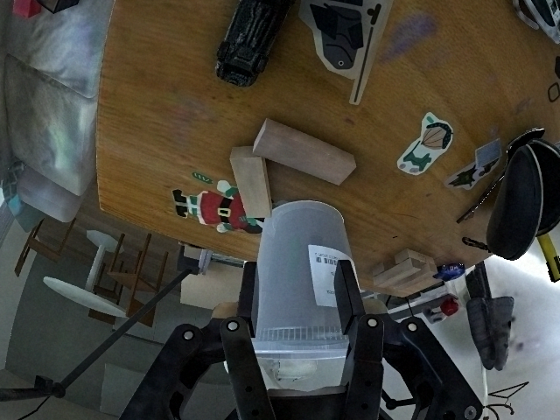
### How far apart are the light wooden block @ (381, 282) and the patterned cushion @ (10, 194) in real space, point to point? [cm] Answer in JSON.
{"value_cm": 188.0}

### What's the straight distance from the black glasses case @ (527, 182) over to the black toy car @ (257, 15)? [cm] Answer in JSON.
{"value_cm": 22.8}

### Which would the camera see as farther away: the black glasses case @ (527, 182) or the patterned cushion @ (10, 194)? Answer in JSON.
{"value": "patterned cushion"}

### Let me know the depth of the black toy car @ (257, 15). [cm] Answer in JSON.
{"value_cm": 9.7}

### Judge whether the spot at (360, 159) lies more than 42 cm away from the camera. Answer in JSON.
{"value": false}

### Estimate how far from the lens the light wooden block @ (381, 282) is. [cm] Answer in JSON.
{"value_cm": 33.9}

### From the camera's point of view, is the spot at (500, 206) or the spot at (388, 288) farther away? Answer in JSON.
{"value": "spot at (388, 288)"}

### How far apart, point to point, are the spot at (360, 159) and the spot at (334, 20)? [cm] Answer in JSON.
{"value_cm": 11.3}

